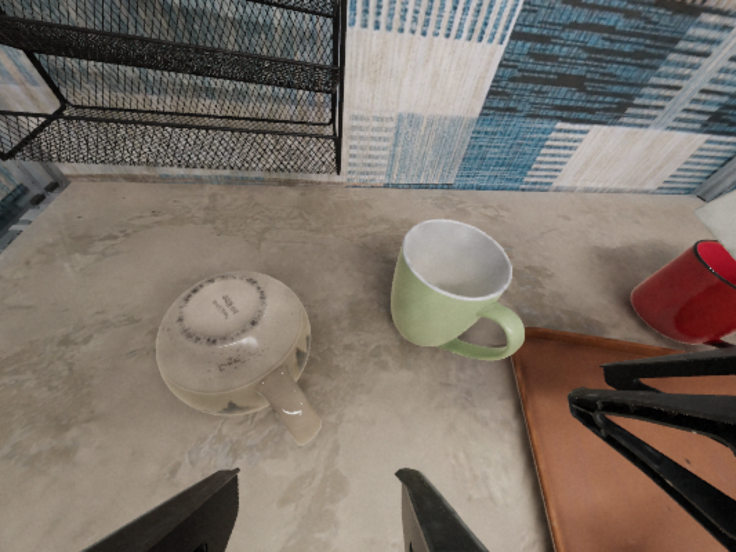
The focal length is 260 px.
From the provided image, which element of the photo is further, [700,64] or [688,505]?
[700,64]

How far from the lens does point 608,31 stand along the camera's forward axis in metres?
0.35

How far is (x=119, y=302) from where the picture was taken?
10.22 inches

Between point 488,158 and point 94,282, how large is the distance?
1.872 feet

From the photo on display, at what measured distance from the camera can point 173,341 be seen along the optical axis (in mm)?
155

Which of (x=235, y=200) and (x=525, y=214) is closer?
(x=235, y=200)

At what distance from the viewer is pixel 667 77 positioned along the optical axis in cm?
39.9

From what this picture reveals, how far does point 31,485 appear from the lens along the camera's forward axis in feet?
0.57

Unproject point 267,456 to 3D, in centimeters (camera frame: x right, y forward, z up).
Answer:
(-7.4, 19.6, -13.3)

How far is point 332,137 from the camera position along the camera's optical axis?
265 mm

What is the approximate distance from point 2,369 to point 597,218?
0.75 metres

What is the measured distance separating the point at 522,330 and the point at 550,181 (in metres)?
0.48

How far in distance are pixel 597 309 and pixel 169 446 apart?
451mm

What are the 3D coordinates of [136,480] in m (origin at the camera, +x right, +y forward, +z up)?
(-0.157, 0.180, -0.139)

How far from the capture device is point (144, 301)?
263mm

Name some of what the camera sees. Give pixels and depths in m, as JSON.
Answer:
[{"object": "light green mug", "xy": [432, 301], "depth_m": 0.186}, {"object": "beige mug", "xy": [211, 352], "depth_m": 0.151}]

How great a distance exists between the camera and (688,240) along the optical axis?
0.44m

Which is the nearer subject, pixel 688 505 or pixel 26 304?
pixel 688 505
